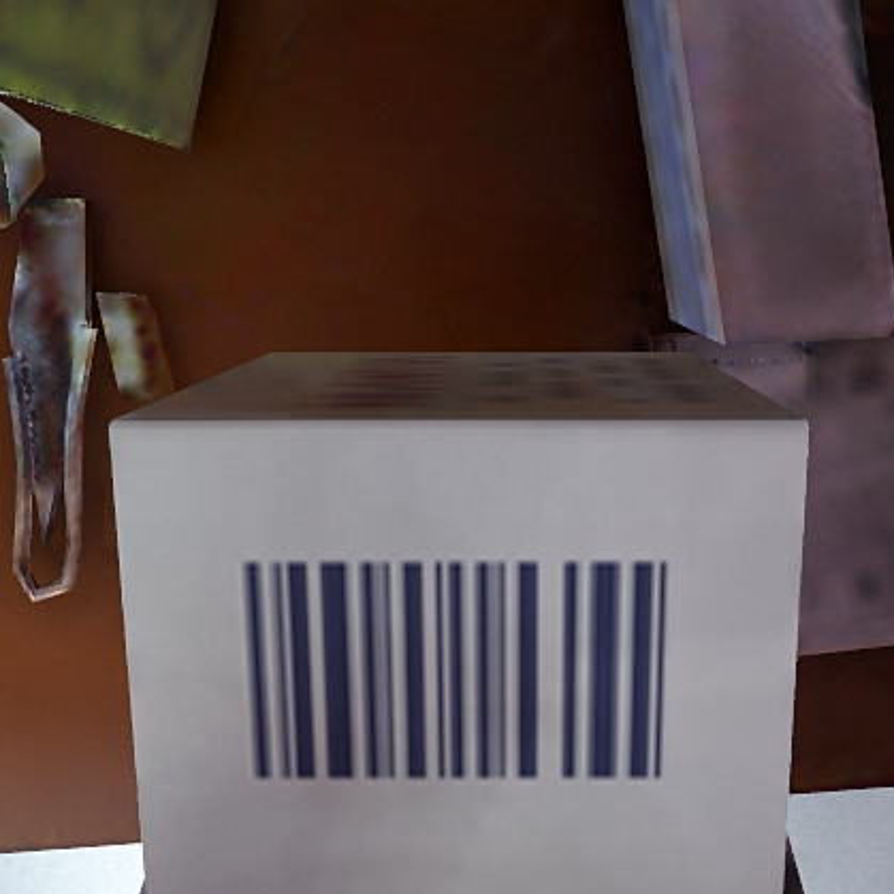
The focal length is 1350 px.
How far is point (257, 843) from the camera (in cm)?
10.0
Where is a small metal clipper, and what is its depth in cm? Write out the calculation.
Location: (35, 325)
Endpoints: (35, 601), (56, 198)
Apparent span = sqrt((56 - 35)**2 + (601 - 198)**2) = 404 px
Physical span ~ 6.6 cm
Depth = focal length * physical span / apparent span = 1350 * 6.6 / 404 = 22.1 cm
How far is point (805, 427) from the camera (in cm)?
9.2
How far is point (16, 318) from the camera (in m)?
0.219
